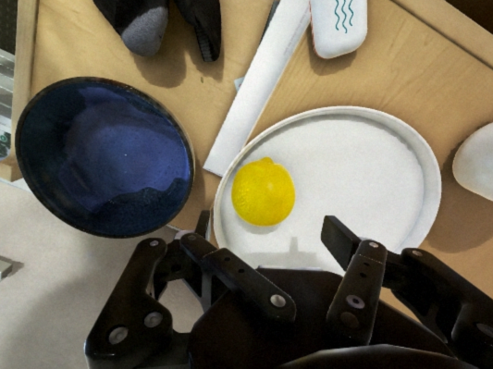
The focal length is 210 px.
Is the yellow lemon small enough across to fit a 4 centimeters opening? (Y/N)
N
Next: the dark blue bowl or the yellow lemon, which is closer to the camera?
the yellow lemon
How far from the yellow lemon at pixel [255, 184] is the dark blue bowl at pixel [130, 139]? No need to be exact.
about 18 centimeters
